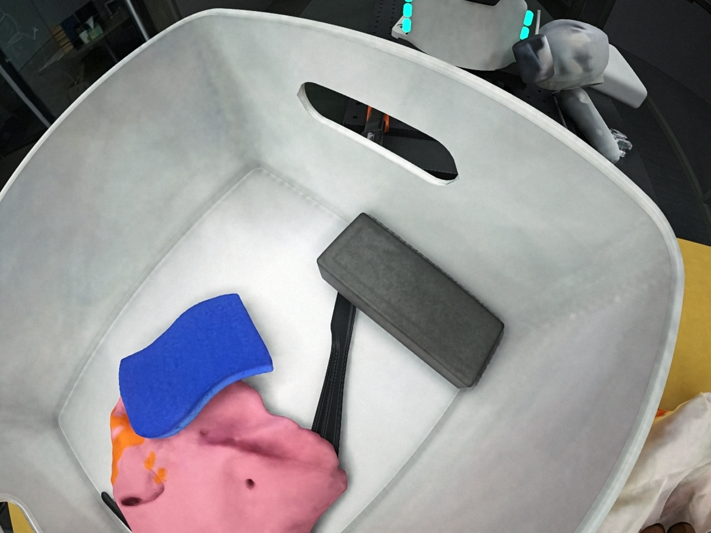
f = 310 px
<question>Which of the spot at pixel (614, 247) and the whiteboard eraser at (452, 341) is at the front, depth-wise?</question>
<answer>spot at pixel (614, 247)</answer>
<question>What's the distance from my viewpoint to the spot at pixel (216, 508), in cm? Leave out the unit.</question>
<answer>13.6</answer>
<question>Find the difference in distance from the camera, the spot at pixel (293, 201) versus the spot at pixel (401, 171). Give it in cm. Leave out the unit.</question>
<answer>10.0</answer>
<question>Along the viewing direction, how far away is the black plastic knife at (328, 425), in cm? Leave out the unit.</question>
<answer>18.6</answer>
